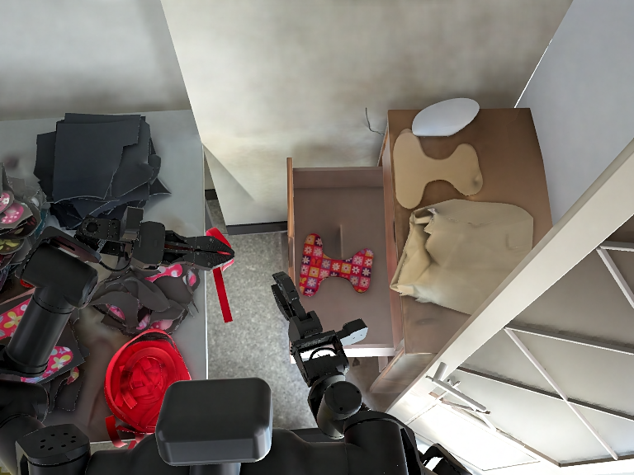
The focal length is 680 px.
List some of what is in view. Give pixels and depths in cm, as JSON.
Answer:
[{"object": "tan template", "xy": [469, 182], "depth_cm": 159.1}, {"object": "black sheet", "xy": [98, 160], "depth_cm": 165.2}, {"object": "red ribbon", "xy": [138, 405], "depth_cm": 154.5}]

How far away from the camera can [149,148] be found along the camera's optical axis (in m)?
1.740

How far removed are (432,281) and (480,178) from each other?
298 millimetres

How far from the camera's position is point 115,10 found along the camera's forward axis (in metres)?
1.511

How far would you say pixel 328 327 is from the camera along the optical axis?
178.7cm

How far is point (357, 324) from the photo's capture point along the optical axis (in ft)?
4.873

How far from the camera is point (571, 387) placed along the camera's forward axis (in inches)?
41.22

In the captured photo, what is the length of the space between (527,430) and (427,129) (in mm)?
719

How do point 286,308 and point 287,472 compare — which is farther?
point 286,308

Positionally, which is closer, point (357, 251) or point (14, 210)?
point (14, 210)

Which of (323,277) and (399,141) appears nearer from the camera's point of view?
(399,141)

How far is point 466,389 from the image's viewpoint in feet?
4.588

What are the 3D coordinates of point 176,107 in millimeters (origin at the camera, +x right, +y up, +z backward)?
(-391, 361, -1896)

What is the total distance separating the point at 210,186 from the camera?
2382 mm

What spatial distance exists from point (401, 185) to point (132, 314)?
70.7 centimetres

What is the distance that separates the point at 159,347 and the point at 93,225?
0.478m

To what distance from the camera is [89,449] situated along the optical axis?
3.310 ft

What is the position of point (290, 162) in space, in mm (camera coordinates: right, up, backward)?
(-72, 200, -1824)
